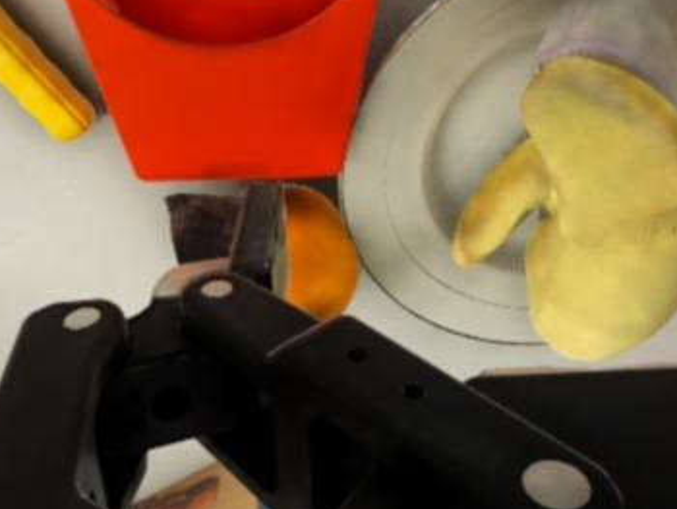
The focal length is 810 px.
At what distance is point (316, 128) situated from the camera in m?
0.219

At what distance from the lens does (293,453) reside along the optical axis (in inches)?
4.06

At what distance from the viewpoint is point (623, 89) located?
182 mm

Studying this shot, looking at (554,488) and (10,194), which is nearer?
(554,488)

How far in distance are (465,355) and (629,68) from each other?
168 millimetres

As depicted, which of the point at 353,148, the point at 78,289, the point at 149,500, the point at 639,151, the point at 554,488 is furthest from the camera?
the point at 149,500

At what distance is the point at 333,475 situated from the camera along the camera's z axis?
0.343 ft

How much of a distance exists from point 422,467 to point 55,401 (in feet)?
0.145

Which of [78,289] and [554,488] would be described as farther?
[78,289]

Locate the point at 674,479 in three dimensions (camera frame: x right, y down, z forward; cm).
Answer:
(3.5, 2.3, 8.6)

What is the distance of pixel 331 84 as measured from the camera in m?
0.206

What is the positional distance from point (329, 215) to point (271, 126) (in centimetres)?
4.2

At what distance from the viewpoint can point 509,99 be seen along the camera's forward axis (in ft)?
0.806

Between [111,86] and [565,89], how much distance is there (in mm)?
111

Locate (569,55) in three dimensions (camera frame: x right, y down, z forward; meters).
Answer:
(0.053, -0.046, 0.184)

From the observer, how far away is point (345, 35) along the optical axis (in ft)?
0.636

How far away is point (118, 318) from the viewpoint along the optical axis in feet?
0.368
